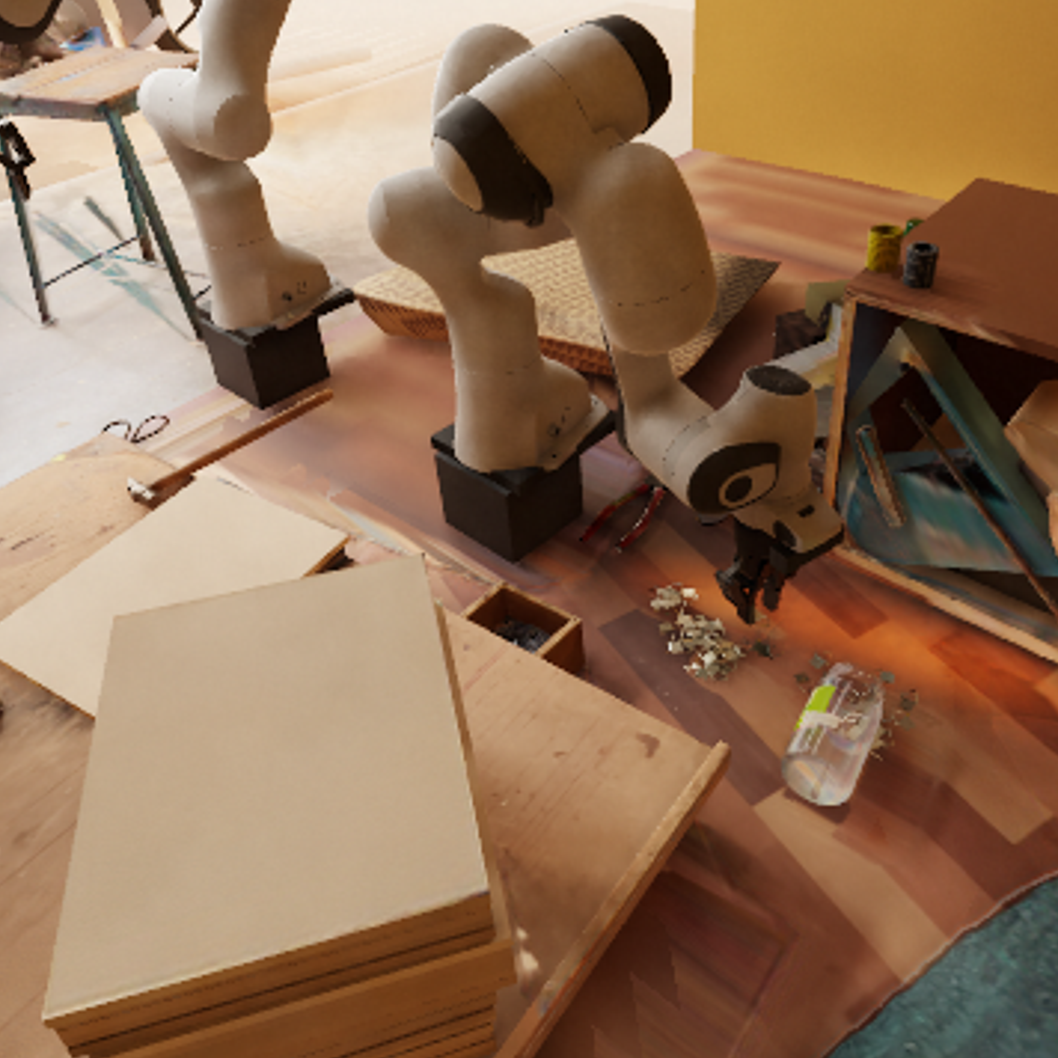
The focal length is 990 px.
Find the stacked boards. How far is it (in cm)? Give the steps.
Pixel: (298, 741)
Opposite edges: (77, 822), (460, 744)
Span in the image = √((460 - 77)² + (822 - 744)²) = 391 px
Physical span ≈ 25.0 cm
Distance = focal length · physical span / span in the image = 990 · 25.0 / 391 = 63.3 cm
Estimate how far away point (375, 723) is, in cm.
70.6
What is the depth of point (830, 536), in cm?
107.9
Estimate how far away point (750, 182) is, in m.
2.47
